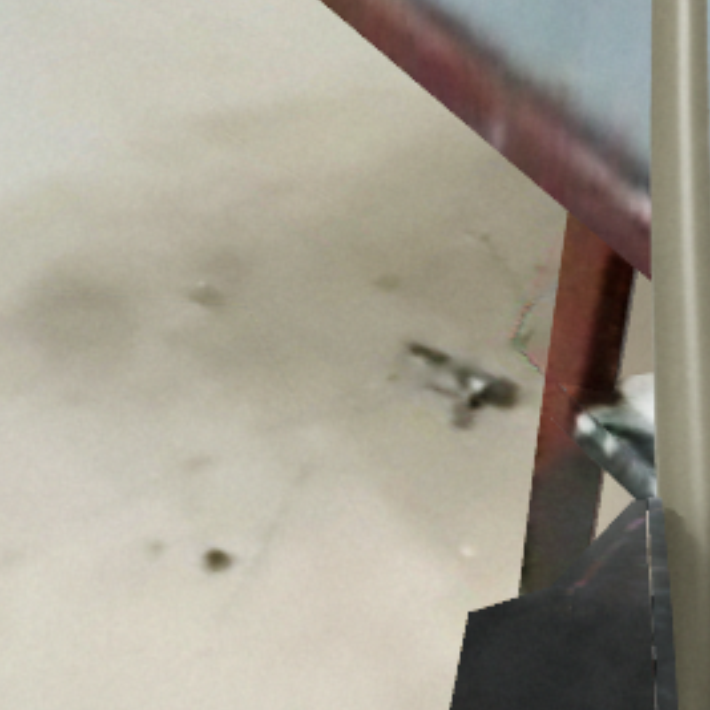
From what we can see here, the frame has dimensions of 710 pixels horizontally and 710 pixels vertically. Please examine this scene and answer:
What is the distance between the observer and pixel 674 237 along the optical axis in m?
0.15

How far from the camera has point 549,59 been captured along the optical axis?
0.42 m

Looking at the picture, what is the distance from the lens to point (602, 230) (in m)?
0.41

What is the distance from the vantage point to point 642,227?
1.309 ft

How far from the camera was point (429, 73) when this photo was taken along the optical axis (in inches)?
18.51

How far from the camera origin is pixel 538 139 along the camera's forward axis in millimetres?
430

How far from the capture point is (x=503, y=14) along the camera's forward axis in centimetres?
43.0

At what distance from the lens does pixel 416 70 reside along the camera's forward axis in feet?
1.56

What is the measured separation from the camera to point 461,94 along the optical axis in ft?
1.50
